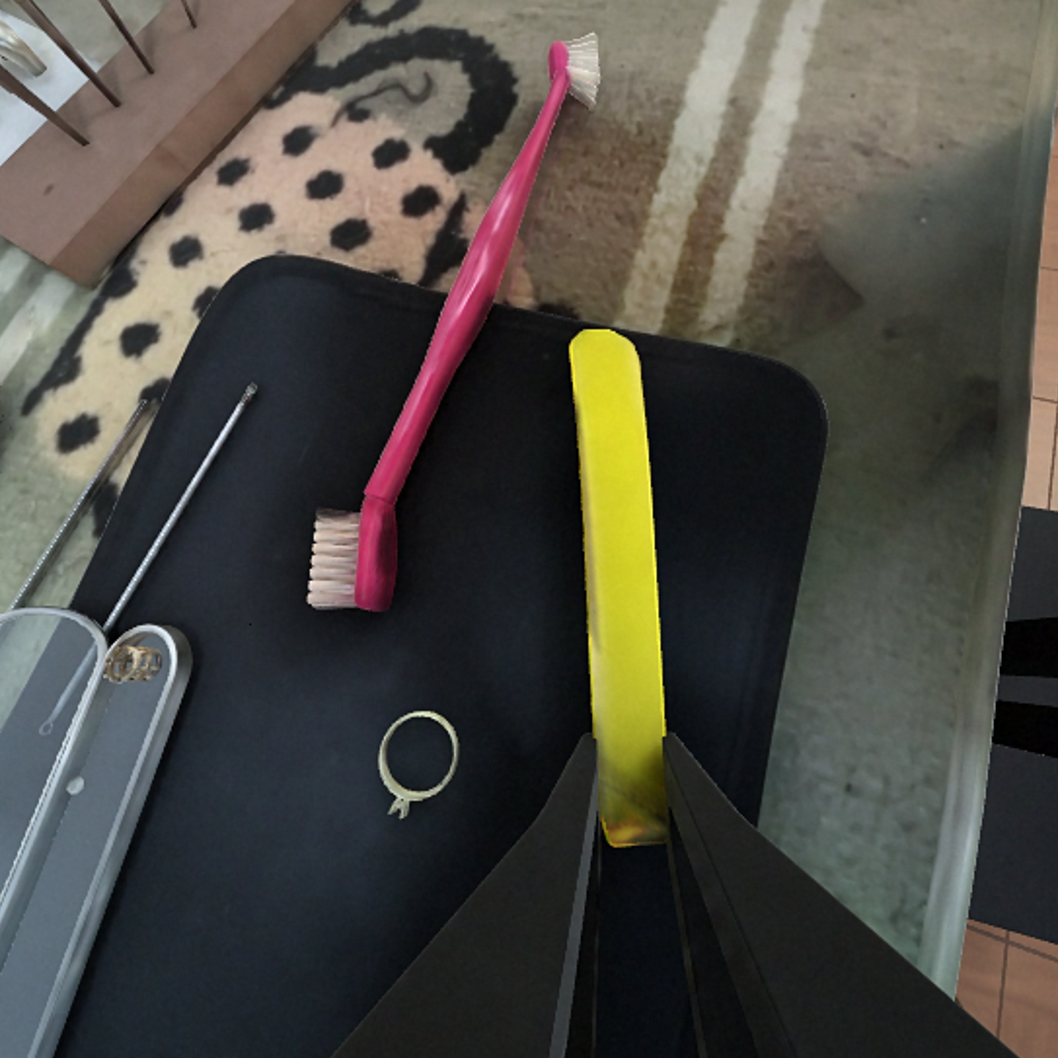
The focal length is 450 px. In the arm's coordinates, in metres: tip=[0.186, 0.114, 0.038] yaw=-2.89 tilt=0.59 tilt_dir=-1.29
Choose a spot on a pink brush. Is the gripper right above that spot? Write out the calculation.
Pink brush: pixel (351, 556)
Going straight down, the gripper lands at: (627, 739)
Gap right in the image ≈ -0.077 m
Gap up in the image ≈ 0.051 m
Image right, in the arm's axes = (cos(yaw), sin(yaw)) = (cos(-2.89), sin(-2.89)) = (-0.969, -0.249)
Image up, in the arm's axes = (-sin(yaw), cos(yaw)) = (0.249, -0.969)
Move = gap right · image right + gap up · image up = -0.077 · (-0.969, -0.249) + 0.051 · (0.249, -0.969) = (0.087, -0.030) m
New position = tip + move = (0.186, 0.114) + (0.087, -0.030) = (0.273, 0.084) m
Distance to move = √(0.087² + (-0.030)²) = 0.092 m
Lined up (within 0.02 m)? 0.092 ≥ 0.02, so no
